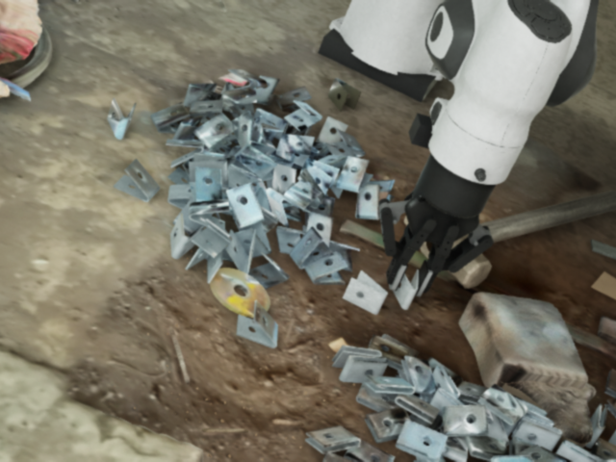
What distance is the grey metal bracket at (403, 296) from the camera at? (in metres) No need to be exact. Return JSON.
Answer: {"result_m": 1.2}
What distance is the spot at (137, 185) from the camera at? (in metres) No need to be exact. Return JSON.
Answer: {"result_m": 1.2}
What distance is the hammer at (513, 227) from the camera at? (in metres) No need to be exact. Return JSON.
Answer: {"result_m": 1.4}
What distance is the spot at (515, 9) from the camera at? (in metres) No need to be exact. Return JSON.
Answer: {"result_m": 1.1}
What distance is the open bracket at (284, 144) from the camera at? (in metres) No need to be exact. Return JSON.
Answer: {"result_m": 1.4}
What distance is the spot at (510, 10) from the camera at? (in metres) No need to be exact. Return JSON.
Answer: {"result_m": 1.1}
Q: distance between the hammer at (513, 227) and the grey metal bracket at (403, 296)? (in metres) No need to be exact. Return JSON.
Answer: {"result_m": 0.2}
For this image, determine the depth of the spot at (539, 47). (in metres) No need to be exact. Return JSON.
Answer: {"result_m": 1.1}
